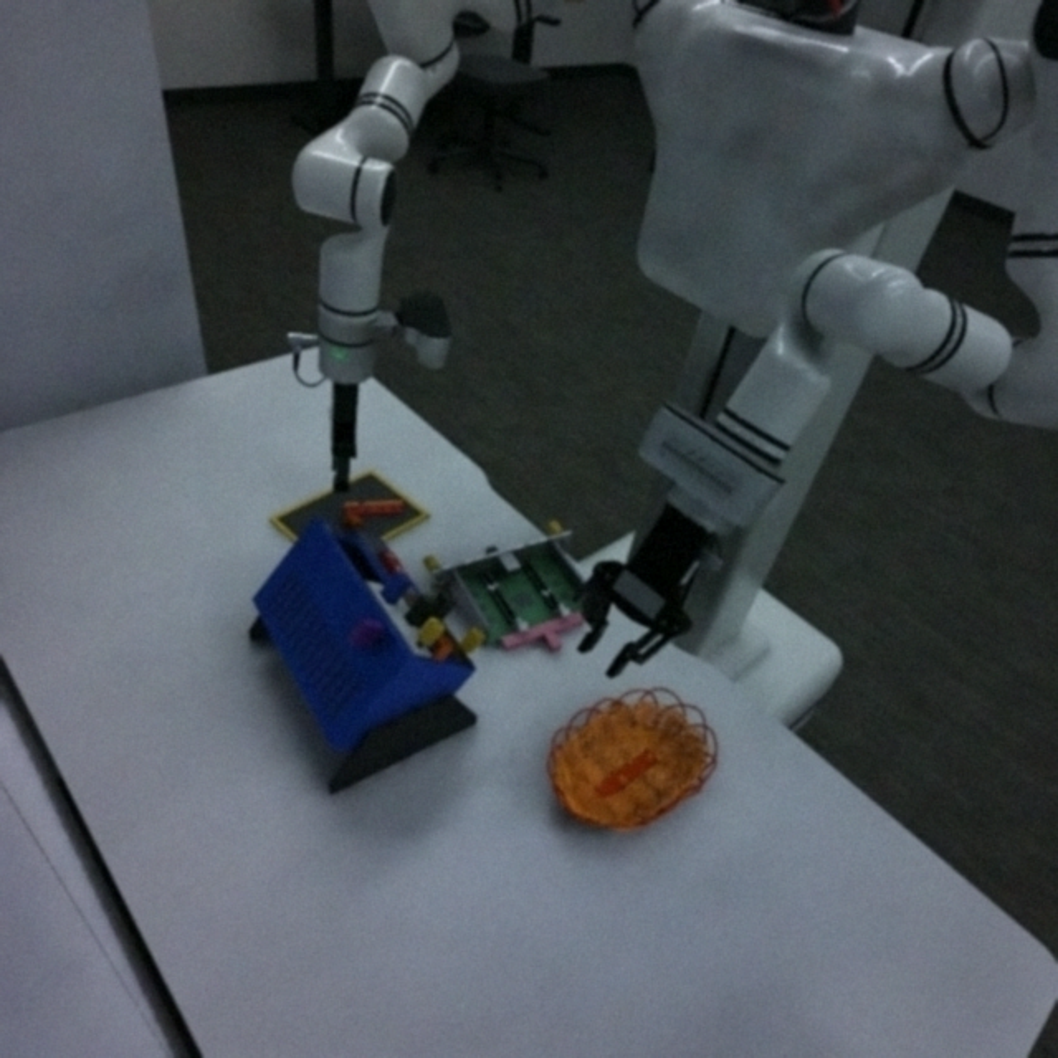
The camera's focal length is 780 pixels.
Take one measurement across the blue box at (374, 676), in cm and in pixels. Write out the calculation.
Actual span ≈ 23.1 cm
Endpoints: (300, 535), (414, 753)
Apparent span = √((414 − 300)² + (753 − 535)²) = 246 px
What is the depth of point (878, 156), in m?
0.66
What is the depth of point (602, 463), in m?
2.36
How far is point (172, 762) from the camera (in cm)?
69.9
